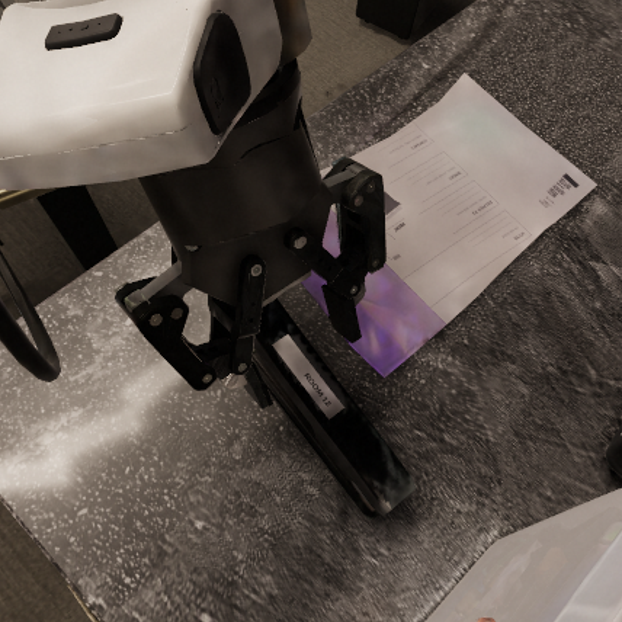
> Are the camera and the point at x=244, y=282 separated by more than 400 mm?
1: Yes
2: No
2
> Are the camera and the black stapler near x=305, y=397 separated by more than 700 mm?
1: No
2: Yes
1
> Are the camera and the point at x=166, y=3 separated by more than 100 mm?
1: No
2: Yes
2
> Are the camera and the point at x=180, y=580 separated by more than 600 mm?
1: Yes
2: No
2
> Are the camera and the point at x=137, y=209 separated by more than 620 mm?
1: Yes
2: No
1
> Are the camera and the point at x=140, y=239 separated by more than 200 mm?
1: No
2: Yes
2
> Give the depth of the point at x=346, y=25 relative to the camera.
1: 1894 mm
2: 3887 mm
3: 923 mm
1
